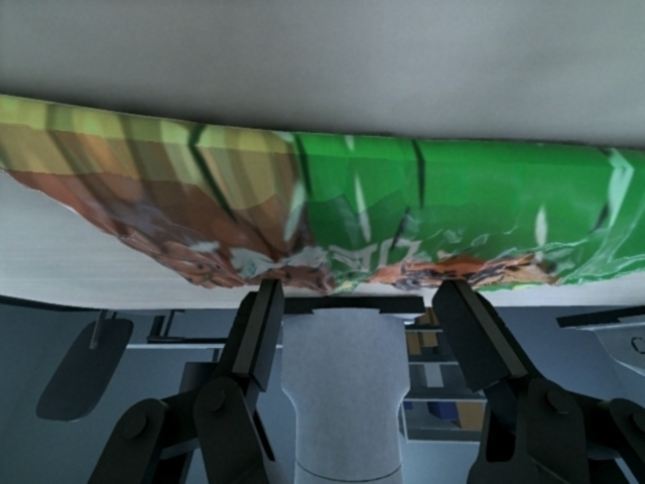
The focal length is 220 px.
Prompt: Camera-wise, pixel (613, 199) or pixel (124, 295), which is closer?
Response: Pixel (613, 199).

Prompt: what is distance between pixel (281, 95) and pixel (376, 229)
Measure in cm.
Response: Around 4.4 cm.

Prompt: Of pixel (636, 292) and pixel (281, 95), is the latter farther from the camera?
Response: No.

